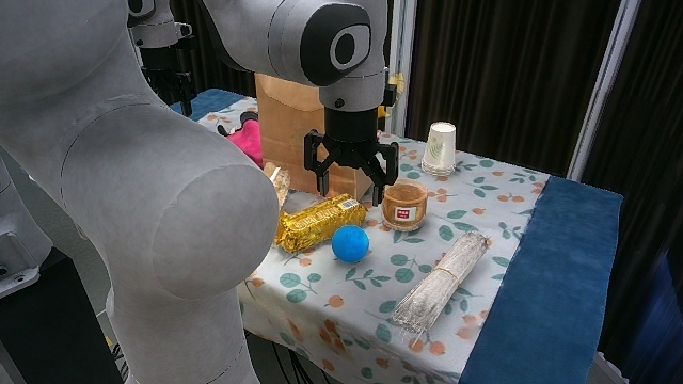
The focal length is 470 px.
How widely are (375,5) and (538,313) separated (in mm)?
491

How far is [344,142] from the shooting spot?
66.5 centimetres

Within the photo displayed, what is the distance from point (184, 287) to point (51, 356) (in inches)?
28.75

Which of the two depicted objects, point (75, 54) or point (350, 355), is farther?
point (350, 355)

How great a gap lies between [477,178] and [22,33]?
0.91 m

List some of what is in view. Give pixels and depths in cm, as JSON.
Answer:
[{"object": "blue round toy", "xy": [347, 244], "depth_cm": 74.7}, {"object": "straws", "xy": [413, 320], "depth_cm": 61.9}, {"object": "gold snack packet", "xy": [300, 237], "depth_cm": 79.2}, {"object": "white paper cups", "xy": [433, 153], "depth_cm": 100.0}]

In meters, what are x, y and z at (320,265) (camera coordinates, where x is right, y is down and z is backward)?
(-0.035, 0.122, -0.778)

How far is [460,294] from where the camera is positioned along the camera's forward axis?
0.72 meters

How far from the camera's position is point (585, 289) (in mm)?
727

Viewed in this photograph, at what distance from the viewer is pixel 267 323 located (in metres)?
0.79

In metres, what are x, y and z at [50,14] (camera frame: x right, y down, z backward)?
(-0.142, -0.087, -0.227)

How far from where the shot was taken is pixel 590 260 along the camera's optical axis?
2.570 feet

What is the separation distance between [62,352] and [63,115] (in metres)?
0.71

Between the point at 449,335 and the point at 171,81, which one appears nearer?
the point at 449,335

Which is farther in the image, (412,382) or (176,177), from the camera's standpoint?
(412,382)

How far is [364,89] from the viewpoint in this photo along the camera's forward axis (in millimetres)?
587

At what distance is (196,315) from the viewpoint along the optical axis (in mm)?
363

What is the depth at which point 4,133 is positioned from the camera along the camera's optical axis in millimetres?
294
